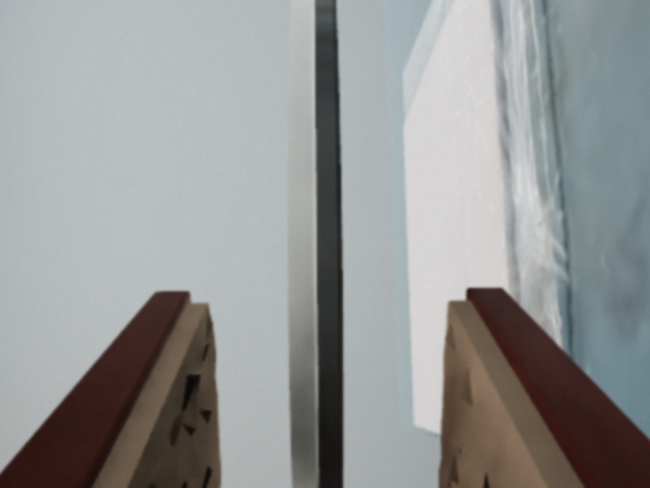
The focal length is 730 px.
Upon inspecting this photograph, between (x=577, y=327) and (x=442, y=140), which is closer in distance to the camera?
(x=577, y=327)

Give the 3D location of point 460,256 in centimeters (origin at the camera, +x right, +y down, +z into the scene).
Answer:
(8.1, 0.7, 44.0)

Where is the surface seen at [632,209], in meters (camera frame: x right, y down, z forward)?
(0.090, -0.010, 0.216)

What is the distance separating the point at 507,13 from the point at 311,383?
30.7cm

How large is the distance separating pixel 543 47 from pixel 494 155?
68 millimetres

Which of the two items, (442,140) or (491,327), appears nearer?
(491,327)

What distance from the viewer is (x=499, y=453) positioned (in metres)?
0.049

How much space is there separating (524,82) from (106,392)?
0.297m

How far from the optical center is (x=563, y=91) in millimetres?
275

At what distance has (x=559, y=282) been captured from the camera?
0.278 meters

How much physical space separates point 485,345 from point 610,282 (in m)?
0.192

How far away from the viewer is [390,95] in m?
0.906

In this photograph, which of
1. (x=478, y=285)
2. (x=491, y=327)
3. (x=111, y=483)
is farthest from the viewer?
(x=478, y=285)

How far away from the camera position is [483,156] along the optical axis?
0.375 metres

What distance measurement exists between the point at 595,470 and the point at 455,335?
2.4cm

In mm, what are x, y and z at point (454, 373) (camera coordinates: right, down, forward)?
(11, 11, 63)

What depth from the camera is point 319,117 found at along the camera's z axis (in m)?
0.071

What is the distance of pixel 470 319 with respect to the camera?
64 millimetres

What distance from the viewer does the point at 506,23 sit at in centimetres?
34.5

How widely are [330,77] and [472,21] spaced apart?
34.8 cm

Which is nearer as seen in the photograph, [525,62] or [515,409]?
[515,409]

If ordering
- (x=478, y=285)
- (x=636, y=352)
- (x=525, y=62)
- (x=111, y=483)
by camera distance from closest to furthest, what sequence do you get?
1. (x=111, y=483)
2. (x=636, y=352)
3. (x=525, y=62)
4. (x=478, y=285)

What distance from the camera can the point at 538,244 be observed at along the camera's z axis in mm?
303
